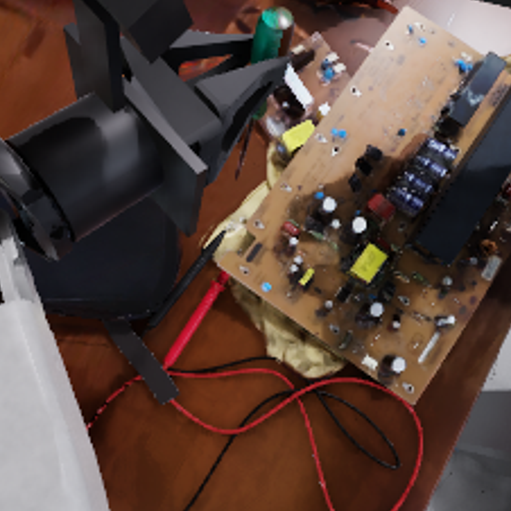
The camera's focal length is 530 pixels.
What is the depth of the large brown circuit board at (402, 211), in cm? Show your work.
Real size ≈ 33.3 cm
Edges: (314, 335), (504, 70)
Size in the image = √((504 − 314)² + (335 − 70)²) = 326 px
Distance = focal length × real size / size in the image = 530 × 33.3 / 326 = 54.1 cm
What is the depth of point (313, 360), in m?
0.488
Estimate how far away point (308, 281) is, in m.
0.495
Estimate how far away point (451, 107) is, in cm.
50.8
